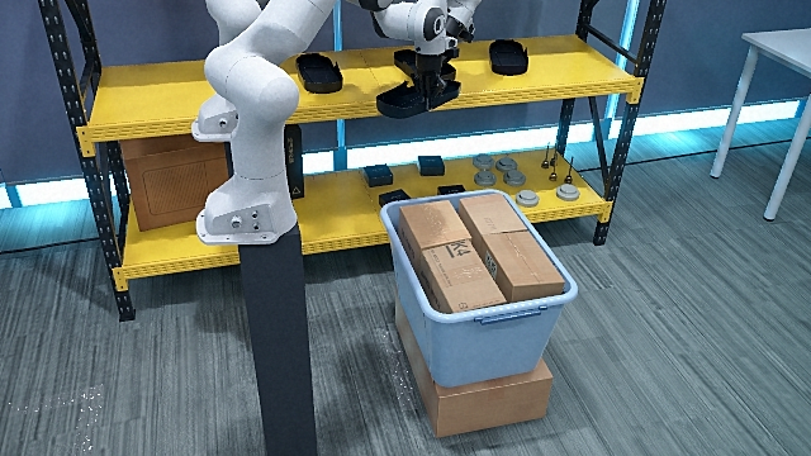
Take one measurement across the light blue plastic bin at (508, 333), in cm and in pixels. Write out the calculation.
Real size ≈ 62.3 cm
Edge pixels: (465, 191), (507, 376)
Size in the image = √((507 - 465)² + (376 - 191)²) = 190 px
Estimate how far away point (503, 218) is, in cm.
215.0
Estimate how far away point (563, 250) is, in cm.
292.0
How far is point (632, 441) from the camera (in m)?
2.102
